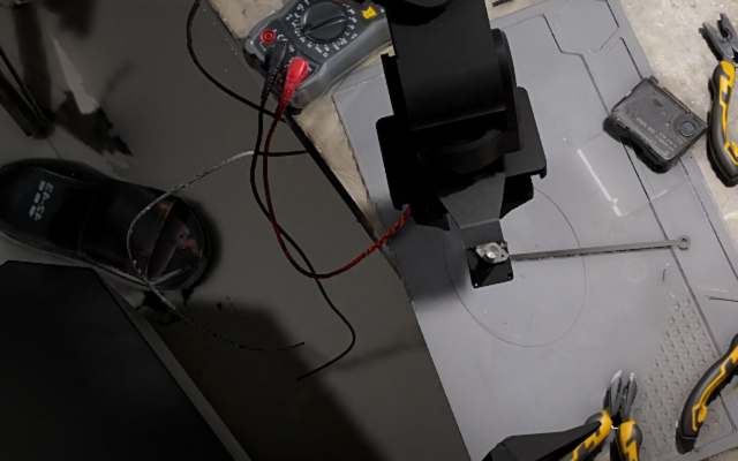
depth at the black clock movement at (667, 131)	100.8 cm
the small yellow black pliers at (729, 165) depth value	99.6 cm
the yellow black long nose pliers at (695, 407) depth (from camera)	94.1 cm
pixel (219, 296) camera distance	160.1 cm
